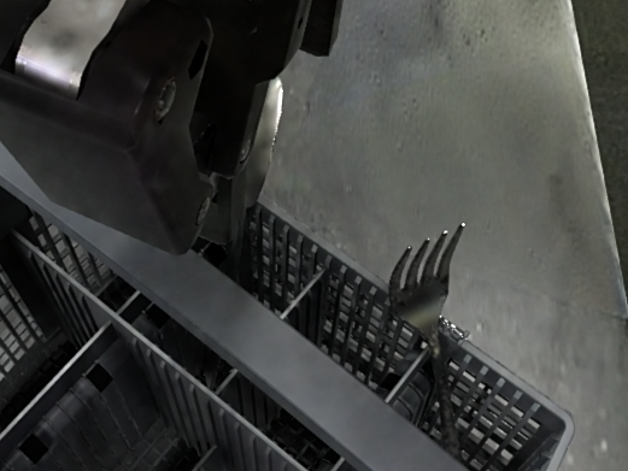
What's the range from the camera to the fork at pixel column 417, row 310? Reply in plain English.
Approximately 35.6cm.
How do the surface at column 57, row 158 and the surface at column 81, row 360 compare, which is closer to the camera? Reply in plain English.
It looks like the surface at column 57, row 158 is nearer.
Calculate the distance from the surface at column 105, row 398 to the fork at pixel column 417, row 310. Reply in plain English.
It comes to 13.2cm.
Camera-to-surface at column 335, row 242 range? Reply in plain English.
Looks like 51.4cm.
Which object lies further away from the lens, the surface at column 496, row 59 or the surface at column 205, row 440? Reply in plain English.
The farther one is the surface at column 496, row 59.
